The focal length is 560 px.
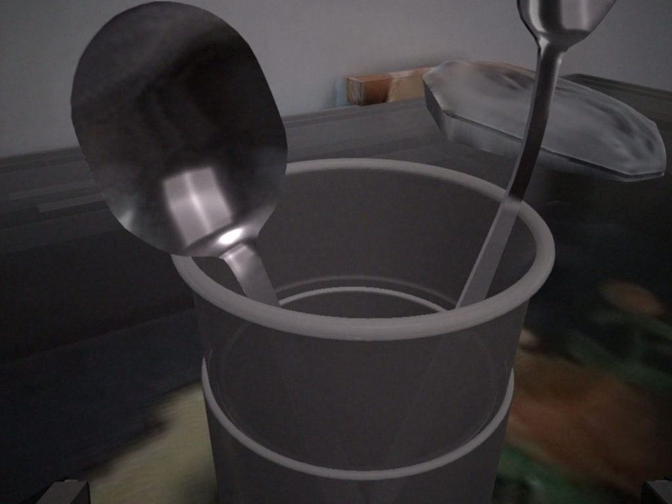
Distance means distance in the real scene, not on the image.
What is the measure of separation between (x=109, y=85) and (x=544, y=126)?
0.089 metres

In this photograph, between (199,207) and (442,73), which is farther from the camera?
(442,73)

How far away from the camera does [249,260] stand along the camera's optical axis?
102 mm

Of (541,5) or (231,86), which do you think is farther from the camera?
(541,5)

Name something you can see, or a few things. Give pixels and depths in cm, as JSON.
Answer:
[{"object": "metal spoon", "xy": [179, 67], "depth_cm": 8.9}, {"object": "small wooden block", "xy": [414, 86], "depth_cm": 68.5}]

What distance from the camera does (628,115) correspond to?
521 millimetres

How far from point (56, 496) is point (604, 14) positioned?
0.485ft

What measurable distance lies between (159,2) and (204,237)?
39mm

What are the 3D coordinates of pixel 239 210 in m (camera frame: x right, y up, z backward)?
(-0.018, 0.008, -0.102)

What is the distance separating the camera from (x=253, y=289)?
10.4 cm

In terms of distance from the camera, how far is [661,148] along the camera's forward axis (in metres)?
0.478

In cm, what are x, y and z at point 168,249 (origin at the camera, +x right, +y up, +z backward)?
(-2.9, 0.0, -9.5)

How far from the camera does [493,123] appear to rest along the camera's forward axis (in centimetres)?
49.6

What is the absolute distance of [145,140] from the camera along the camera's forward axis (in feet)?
0.299

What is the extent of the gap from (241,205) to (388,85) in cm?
59.7

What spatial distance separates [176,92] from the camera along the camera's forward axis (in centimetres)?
9.1

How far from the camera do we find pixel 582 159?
450mm
